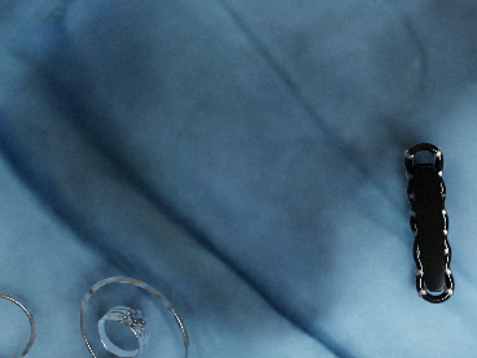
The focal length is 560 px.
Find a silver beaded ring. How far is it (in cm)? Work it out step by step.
Position in the image: (140, 340)
Endpoints: (106, 313), (142, 349)
Span in pixels = √((142 − 106)² + (349 − 313)²) = 51 px
True span ≈ 1.8 cm
Distance = focal length × true span ÷ span in pixels = 560 × 1.8 ÷ 51 = 19.8 cm
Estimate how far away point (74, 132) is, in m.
0.19
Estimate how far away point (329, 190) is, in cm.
20.0
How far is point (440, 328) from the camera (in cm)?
20.6
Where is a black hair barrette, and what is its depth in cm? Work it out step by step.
Position in the image: (432, 238)
Endpoints: (422, 142), (436, 303)
Span in pixels = √((436 − 422)² + (303 − 142)²) = 162 px
True span ≈ 5.6 cm
Distance = focal length × true span ÷ span in pixels = 560 × 5.6 ÷ 162 = 19.4 cm
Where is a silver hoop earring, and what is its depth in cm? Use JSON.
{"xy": [182, 328], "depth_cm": 19.5}
